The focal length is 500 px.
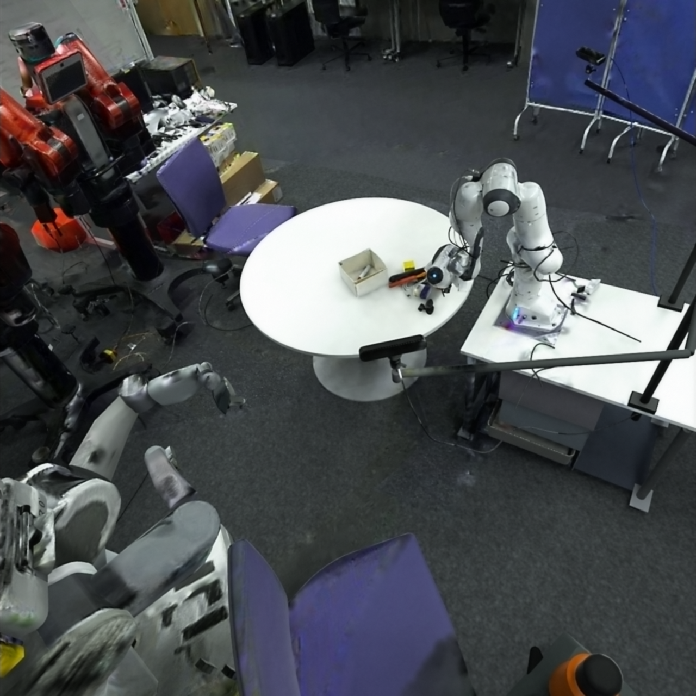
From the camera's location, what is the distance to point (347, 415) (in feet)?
9.309

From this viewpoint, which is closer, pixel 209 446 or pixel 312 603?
pixel 312 603

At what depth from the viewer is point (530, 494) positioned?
2395 millimetres

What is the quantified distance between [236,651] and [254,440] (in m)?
1.658

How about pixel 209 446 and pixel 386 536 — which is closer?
pixel 386 536

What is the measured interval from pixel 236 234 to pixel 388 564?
226.0 cm

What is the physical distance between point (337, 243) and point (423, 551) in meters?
1.591

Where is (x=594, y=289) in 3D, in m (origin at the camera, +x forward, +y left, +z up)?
(2.158, -1.059, 0.253)

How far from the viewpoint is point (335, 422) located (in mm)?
2817

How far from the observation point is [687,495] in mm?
2296

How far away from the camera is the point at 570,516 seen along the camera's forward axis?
2.300 metres

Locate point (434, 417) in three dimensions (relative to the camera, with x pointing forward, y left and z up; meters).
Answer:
(2.752, -0.472, -0.383)

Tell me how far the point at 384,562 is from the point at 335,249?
1582mm

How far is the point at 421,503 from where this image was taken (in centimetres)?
243.5

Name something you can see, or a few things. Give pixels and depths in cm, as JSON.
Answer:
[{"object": "purple chair", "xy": [203, 188], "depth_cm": 320.5}, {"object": "white open box", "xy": [359, 261], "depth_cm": 249.8}]

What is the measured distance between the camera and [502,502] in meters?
2.386

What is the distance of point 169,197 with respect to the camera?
9.747 ft

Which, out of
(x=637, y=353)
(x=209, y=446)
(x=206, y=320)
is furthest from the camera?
(x=206, y=320)
